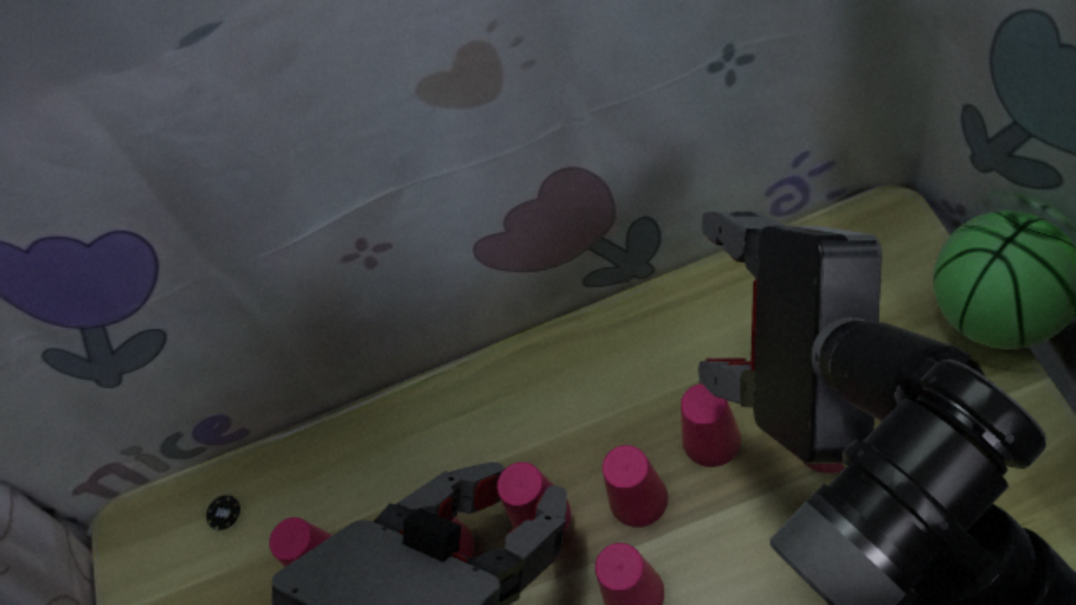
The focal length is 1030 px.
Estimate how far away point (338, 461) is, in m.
1.124
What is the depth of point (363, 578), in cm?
78.3
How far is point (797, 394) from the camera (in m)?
0.659
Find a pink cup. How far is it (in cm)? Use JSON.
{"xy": [636, 499], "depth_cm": 96.2}
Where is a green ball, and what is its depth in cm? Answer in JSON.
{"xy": [1024, 281], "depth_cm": 91.8}
